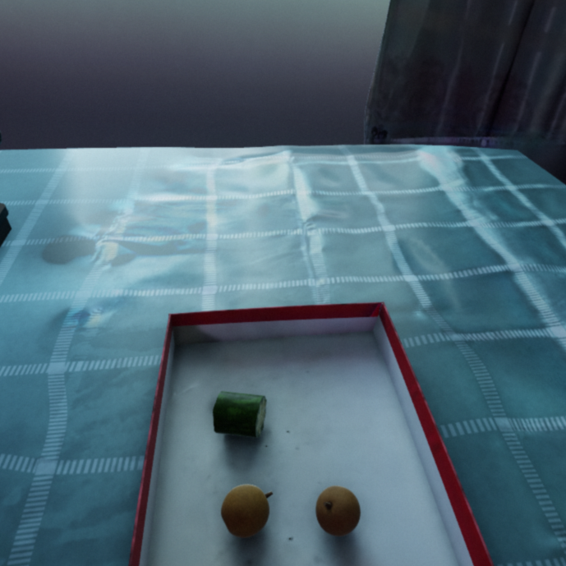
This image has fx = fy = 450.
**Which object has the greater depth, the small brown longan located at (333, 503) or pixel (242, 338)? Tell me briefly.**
Pixel (242, 338) is the farther one.

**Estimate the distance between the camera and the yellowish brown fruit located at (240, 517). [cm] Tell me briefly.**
Approximately 25.6 cm.

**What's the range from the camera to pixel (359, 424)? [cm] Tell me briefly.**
Its depth is about 33.4 cm.

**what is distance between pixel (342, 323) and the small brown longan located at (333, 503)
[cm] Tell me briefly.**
They're about 16.5 cm apart.

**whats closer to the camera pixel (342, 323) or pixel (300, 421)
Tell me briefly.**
Going with pixel (300, 421).

